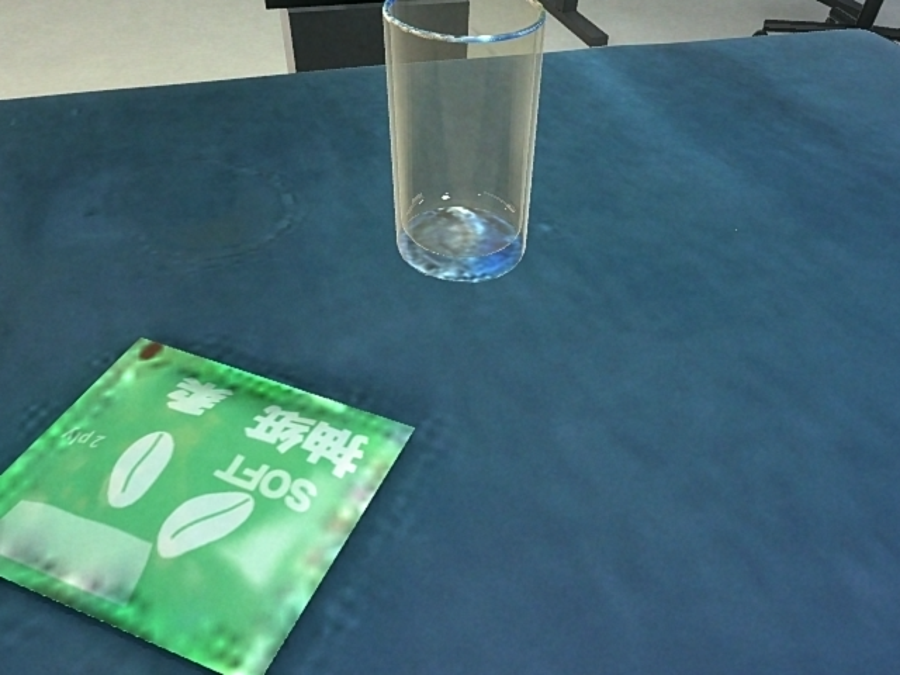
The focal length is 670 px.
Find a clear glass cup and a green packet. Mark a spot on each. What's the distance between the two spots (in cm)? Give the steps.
Clear glass cup: at (467, 234), depth ≈ 25.5 cm
Green packet: at (239, 498), depth ≈ 19.1 cm
Gap in the image plane ≈ 10.8 cm
Depth gap = 25.5 − 19.1 = 6.4 cm
Total distance = √(gap in the image plane² + depth gap²) = √(10.8² + 6.4²) = 12.6 cm
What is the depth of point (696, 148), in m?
0.360
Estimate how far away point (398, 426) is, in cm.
21.4
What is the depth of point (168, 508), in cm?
18.6
